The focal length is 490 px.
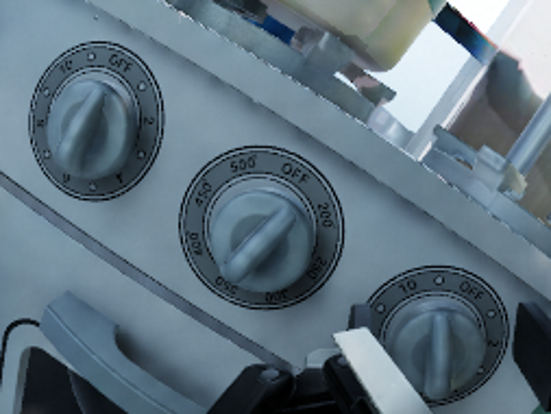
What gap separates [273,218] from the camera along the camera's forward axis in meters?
0.158

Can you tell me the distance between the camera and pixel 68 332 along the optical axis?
0.539ft

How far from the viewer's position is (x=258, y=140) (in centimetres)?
16.5

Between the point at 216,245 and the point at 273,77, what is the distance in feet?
0.191

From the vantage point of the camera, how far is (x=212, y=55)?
0.516 ft

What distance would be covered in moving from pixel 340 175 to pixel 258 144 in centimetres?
3.0

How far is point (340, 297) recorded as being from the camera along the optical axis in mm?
171

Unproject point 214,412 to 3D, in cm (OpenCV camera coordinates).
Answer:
(-1.4, 4.3, 9.8)

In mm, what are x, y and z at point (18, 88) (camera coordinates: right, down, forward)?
(-103, -48, 175)

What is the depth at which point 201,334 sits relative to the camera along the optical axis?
18.1cm

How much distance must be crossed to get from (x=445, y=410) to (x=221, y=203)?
0.387 ft

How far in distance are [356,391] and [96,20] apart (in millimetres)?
152

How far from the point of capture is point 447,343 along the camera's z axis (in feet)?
0.508

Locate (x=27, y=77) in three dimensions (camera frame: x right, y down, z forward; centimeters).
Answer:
(-9.8, -5.2, 17.4)

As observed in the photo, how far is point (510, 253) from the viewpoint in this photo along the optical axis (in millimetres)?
154

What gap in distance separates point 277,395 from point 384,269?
0.075 m

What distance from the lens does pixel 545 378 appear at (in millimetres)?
120

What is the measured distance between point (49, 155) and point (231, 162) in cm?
7.4
